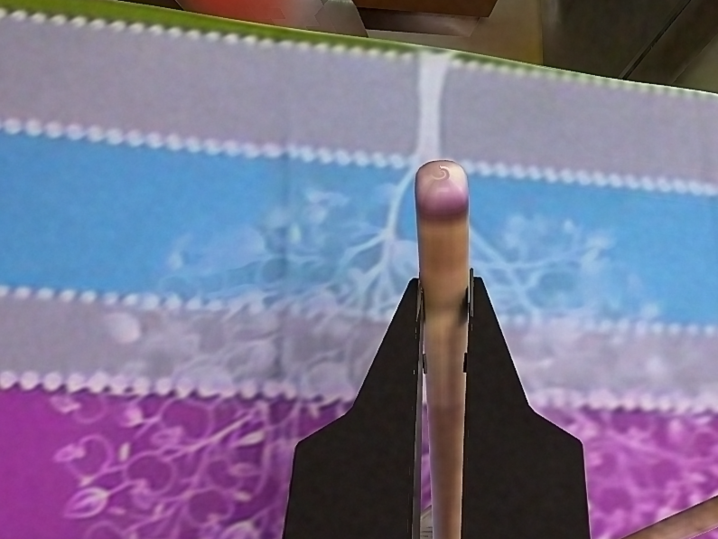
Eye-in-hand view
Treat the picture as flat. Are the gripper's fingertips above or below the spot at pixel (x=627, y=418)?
The gripper's fingertips appear above the spot at pixel (x=627, y=418) in the picture.
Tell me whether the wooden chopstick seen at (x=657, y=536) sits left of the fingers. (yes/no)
no
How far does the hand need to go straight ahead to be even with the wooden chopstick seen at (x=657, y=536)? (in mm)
60 mm along the approach axis.
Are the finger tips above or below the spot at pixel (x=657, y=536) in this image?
In the image, the finger tips are above the spot at pixel (x=657, y=536).
